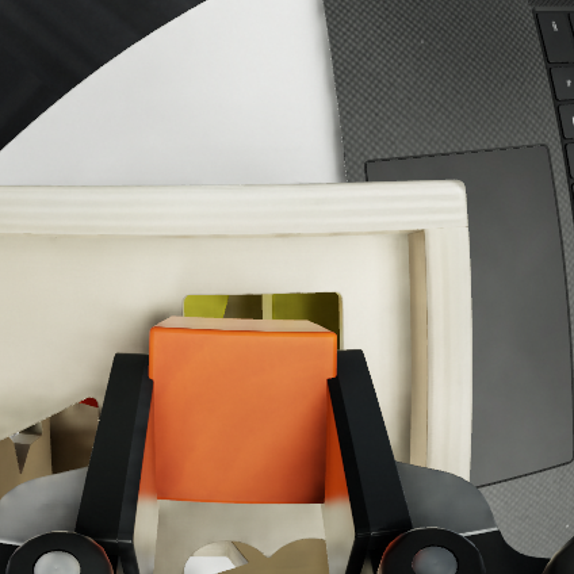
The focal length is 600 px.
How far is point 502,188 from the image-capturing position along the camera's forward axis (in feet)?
0.840

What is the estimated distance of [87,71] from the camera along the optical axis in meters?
0.923

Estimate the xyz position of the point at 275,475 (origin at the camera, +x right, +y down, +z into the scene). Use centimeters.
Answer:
(-0.1, 3.0, 9.2)

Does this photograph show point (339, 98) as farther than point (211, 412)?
Yes

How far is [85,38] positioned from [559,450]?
3.144 feet

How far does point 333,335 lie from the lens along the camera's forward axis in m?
0.093

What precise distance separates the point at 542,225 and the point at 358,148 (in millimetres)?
94

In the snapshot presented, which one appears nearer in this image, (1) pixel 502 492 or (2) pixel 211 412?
(2) pixel 211 412

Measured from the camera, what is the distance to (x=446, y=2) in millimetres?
252

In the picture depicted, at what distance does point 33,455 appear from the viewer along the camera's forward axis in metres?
0.218

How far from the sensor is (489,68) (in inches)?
10.02

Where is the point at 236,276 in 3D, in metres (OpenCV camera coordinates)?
(-0.011, -0.002, 0.130)

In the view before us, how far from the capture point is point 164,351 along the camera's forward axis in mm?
90

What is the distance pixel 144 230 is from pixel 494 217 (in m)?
0.186

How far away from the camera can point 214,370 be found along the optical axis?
9.1 cm

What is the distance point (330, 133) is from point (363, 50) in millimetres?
40

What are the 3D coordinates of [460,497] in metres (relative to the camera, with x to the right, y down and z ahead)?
(0.024, 0.029, 0.077)

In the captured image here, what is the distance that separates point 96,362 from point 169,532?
0.043 m

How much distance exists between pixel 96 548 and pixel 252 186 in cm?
7.8

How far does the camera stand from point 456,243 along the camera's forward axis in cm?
12.2
